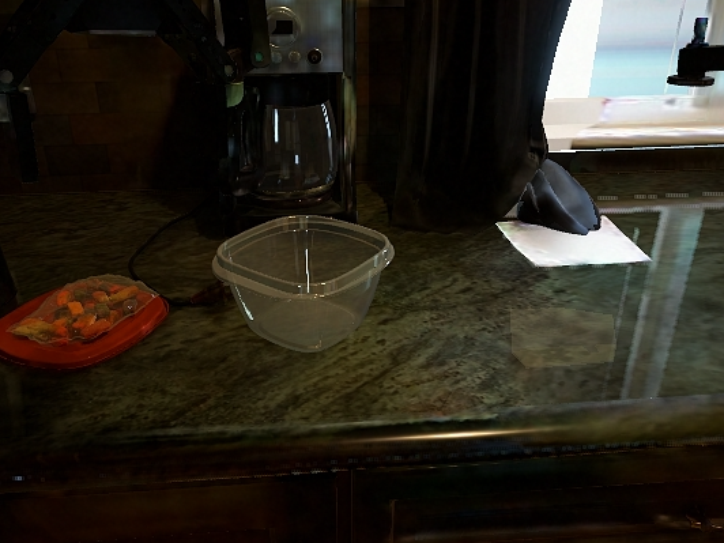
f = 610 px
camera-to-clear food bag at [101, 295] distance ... 64 cm
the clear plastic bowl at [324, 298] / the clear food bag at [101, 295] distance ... 26 cm
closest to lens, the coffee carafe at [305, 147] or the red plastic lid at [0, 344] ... The red plastic lid
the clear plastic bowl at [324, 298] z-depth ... 55 cm
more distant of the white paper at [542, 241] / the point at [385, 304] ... The white paper at [542, 241]
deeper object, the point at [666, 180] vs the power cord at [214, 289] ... The point at [666, 180]
